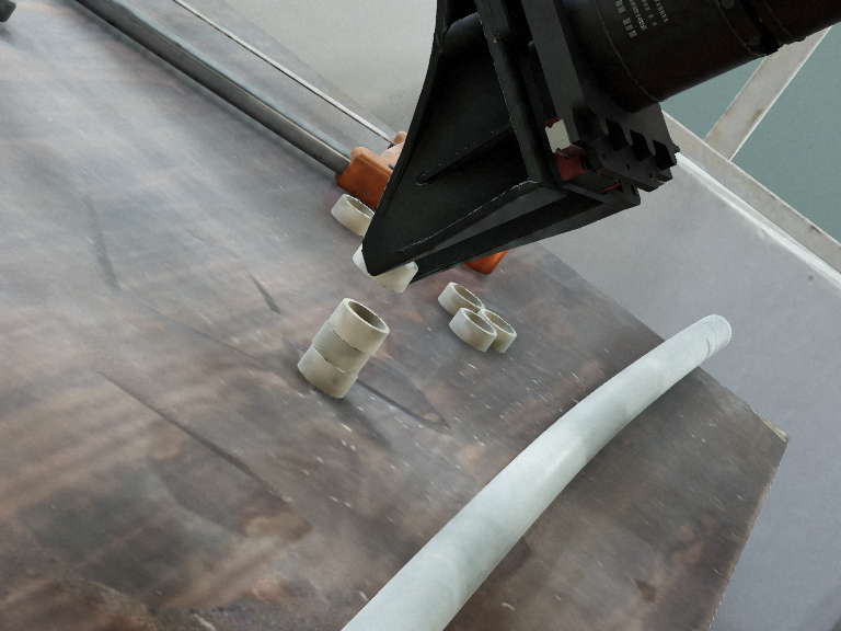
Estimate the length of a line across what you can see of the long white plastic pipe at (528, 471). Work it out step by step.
Real span: about 2.2 cm
Edges: (514, 457), (555, 498)
Apparent span = sqrt((555 - 514)^2 + (498 - 457)^2) = 58 px
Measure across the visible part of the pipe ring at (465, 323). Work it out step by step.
Real span: about 2.1 cm
Edges: (454, 315), (491, 343)
Apparent span = sqrt((491 - 454)^2 + (343 - 315)^2) = 46 px
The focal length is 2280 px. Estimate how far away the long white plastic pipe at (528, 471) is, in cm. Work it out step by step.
Depth = focal length * real span / apparent span = 2280 * 2.2 / 58 = 86.5 cm
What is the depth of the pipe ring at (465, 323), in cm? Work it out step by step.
Depth = focal length * real span / apparent span = 2280 * 2.1 / 46 = 104.1 cm
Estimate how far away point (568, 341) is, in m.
1.19
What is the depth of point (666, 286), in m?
1.71
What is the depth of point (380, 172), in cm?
116.0
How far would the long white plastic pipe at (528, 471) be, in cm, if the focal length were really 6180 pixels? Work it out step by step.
Depth = focal length * real span / apparent span = 6180 * 2.2 / 58 = 234.4 cm
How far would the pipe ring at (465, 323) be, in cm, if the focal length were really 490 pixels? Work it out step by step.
Depth = focal length * real span / apparent span = 490 * 2.1 / 46 = 22.4 cm
